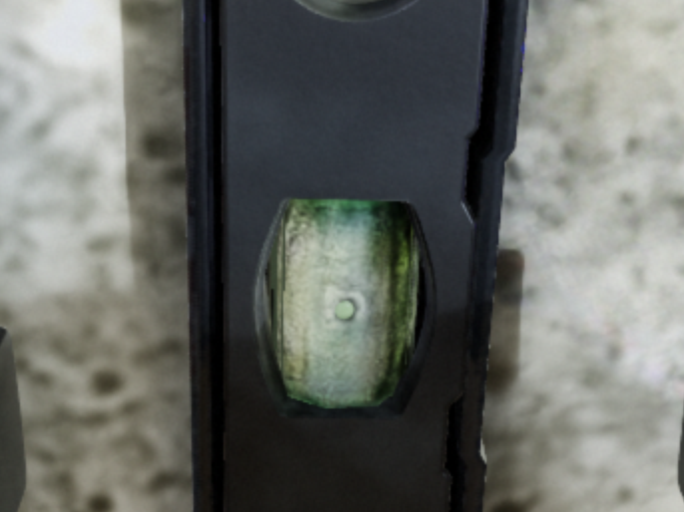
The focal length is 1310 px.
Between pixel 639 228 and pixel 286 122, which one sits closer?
pixel 286 122

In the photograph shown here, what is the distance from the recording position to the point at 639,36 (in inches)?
6.46

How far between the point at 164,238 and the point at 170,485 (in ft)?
0.129

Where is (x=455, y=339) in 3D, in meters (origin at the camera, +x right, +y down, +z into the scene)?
(0.014, 0.010, 0.163)

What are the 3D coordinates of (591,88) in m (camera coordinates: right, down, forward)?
(0.032, -0.021, 0.167)

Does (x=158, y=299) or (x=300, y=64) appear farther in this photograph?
(x=158, y=299)

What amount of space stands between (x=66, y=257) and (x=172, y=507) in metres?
0.042

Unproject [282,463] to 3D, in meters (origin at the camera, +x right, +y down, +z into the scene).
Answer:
(-0.008, 0.027, 0.170)

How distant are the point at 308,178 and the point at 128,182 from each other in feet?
0.096

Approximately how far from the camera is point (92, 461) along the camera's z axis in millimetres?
188

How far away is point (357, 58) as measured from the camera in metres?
0.148

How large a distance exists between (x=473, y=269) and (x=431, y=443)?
0.082ft

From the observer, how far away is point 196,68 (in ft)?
0.487

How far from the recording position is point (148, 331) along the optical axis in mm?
180

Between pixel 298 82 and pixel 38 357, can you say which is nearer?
pixel 298 82

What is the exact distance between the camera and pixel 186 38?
14.8cm

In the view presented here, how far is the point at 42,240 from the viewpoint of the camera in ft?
0.571

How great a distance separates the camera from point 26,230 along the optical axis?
174mm

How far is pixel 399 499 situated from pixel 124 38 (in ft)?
0.228

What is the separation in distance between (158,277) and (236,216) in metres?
0.025

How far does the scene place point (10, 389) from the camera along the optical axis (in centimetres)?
14.0
